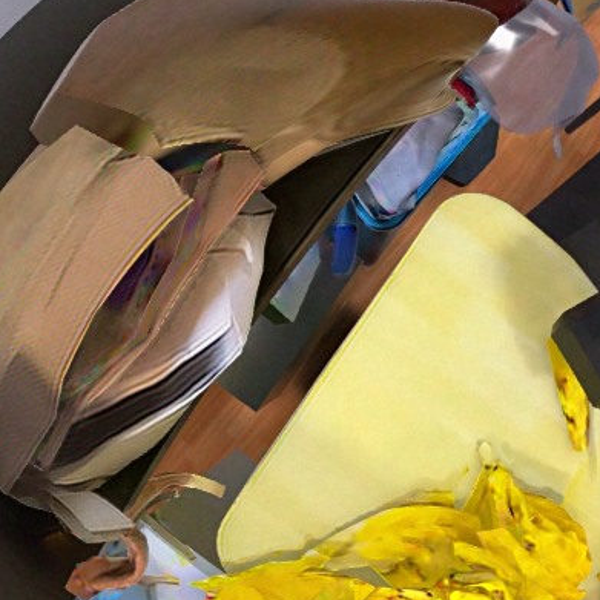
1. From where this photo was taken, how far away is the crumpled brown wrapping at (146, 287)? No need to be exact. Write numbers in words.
Twenty centimetres.
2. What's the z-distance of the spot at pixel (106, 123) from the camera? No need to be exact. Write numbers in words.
Twenty centimetres.
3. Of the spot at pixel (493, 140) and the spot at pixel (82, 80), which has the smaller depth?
The spot at pixel (82, 80).
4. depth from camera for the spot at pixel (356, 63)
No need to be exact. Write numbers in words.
Fifteen centimetres.
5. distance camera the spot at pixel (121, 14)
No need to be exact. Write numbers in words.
Twenty-six centimetres.
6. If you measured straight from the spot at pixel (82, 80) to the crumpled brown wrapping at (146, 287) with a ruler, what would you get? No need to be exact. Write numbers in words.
Seventeen centimetres.
